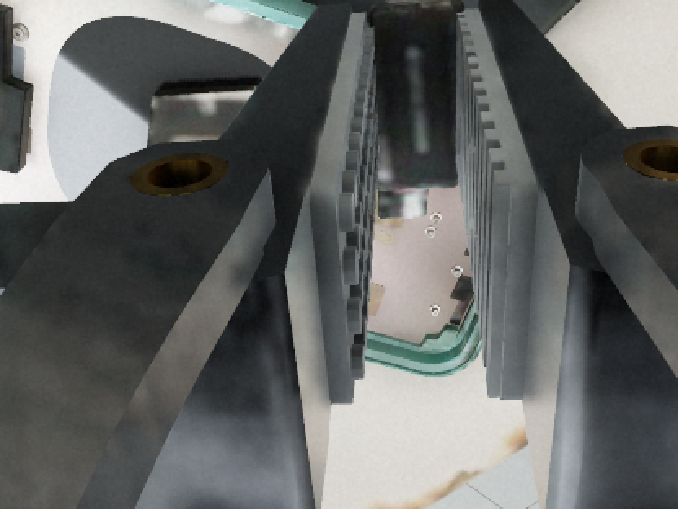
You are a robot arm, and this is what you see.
Operator: I'd like to know which is nearer the camera: the surface at (171, 392) or the surface at (501, 349).
Robot: the surface at (171, 392)
Operator: Tell me the distance from the camera to the surface at (538, 131). (Unit: centimetres)
Robot: 6.1 centimeters
Operator: Which is the more distant of the surface at (665, 97) and the surface at (299, 93)?
Robot: the surface at (665, 97)
Operator: distance from camera to the surface at (473, 328), in centimetres?
Robot: 16.9 centimeters
Operator: Are the camera and the surface at (528, 35) more than 6.4 centimeters apart?
Robot: yes
Operator: The surface at (501, 349) from the surface at (665, 97), distance, in centimetres?
Robot: 10.4 centimeters
